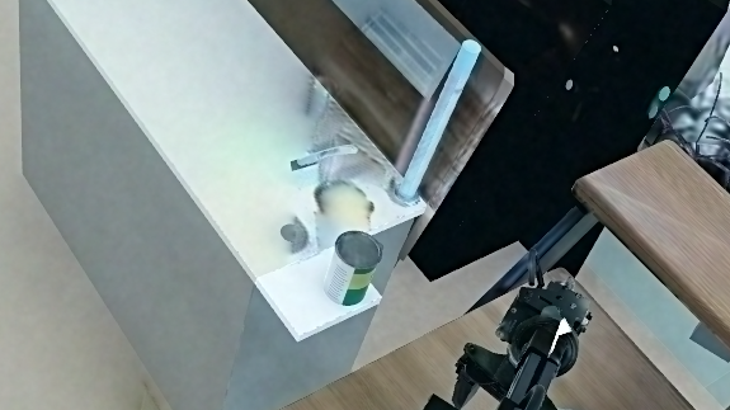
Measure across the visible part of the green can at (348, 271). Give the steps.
Real size ≈ 9.9 cm
Endpoints: (335, 302), (366, 232)
Size in the image = √((366 - 335)² + (302 - 232)²) = 77 px
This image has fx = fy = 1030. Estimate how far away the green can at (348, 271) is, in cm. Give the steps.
Depth = focal length × real size / size in the image = 1030 × 9.9 / 77 = 132.4 cm
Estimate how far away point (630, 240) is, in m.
1.11
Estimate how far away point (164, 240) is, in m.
1.56
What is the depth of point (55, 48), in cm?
167.3
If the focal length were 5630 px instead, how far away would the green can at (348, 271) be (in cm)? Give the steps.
Depth = focal length × real size / size in the image = 5630 × 9.9 / 77 = 723.9 cm
